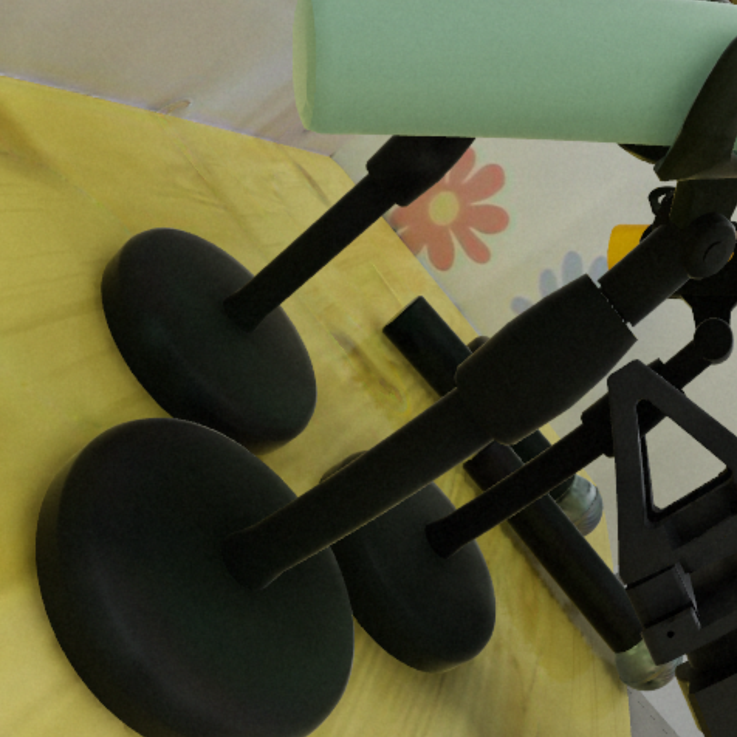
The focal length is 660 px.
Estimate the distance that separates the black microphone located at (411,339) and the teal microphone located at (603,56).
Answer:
About 37.9 cm
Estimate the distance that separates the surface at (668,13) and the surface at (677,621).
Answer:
About 18.2 cm
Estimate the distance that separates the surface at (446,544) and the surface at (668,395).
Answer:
About 11.0 cm
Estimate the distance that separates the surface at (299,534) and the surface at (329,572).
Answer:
About 5.5 cm
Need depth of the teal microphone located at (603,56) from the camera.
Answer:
About 8.8 cm
